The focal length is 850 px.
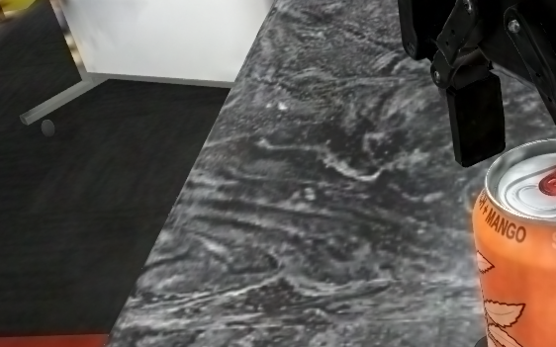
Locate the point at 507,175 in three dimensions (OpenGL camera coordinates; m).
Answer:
(0.089, -0.001, -0.328)

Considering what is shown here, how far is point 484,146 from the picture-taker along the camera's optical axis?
1.173 feet

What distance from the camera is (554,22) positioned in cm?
25.6

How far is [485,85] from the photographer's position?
345 millimetres

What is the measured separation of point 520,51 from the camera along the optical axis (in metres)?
0.269

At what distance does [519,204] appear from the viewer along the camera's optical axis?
31.1 centimetres

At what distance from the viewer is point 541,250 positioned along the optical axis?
29.7cm

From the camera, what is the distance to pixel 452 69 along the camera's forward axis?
325 mm

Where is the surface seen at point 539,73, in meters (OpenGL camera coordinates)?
(0.081, 0.031, -0.261)

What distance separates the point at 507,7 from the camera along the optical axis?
0.911 ft

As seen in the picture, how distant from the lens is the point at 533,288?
0.305m

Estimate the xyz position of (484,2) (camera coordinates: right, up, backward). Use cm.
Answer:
(6.9, 5.7, -28.3)
